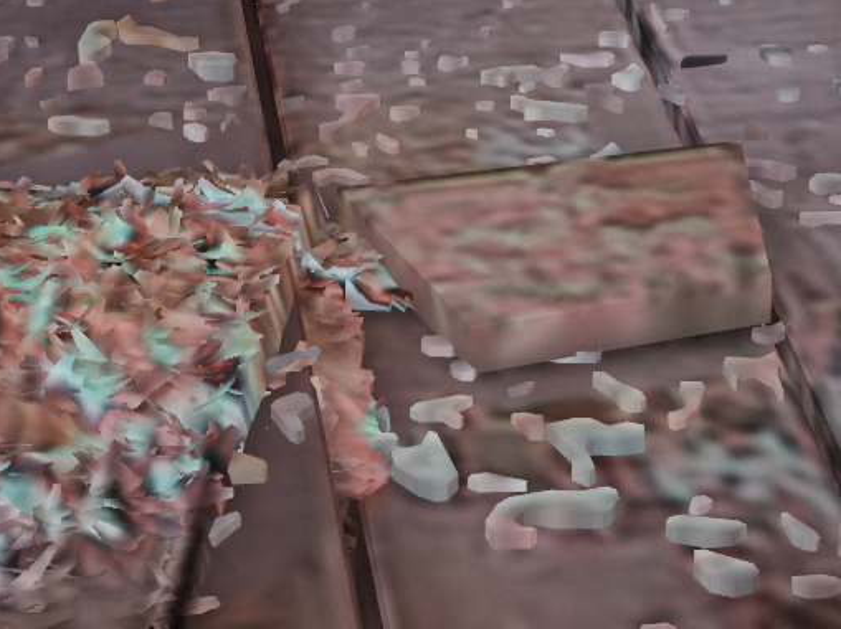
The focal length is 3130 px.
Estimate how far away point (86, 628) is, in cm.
35.3
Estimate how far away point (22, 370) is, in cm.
39.2
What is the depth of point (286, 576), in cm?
36.4
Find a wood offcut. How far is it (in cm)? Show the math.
Position in the image: (650, 227)
Endpoints: (393, 281), (762, 238)
Span in pixels = √((762 − 393)² + (281 − 238)²) = 371 px
Physical span ≈ 5.1 cm
Distance = focal length × physical span / span in pixels = 3130 × 5.1 / 371 = 43.0 cm
